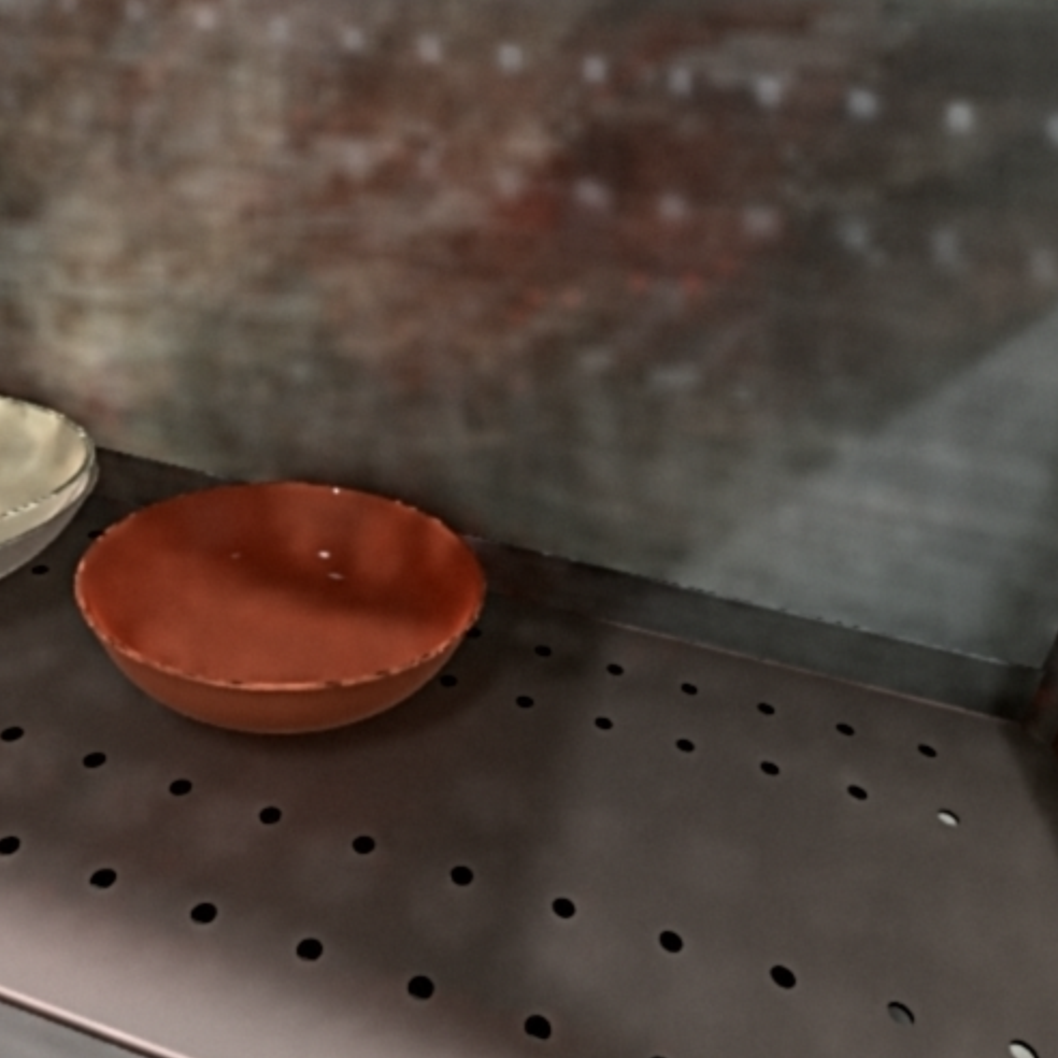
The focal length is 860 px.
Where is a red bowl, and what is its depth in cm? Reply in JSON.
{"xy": [237, 594], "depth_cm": 42.3}
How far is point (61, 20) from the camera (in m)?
0.426
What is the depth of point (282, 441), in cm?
47.9
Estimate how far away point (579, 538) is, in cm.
45.4
